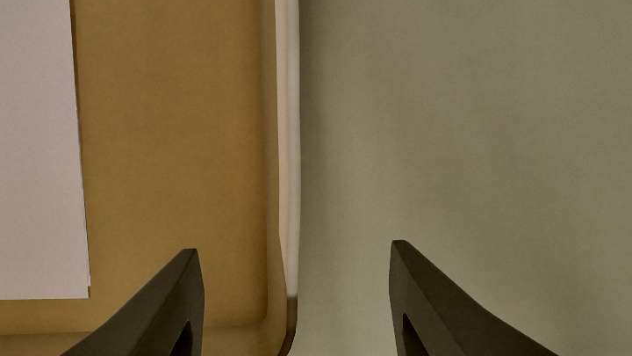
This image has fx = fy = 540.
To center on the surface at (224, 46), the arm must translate left.
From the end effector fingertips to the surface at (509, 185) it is 80 mm.
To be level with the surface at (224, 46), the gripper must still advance 56 mm.
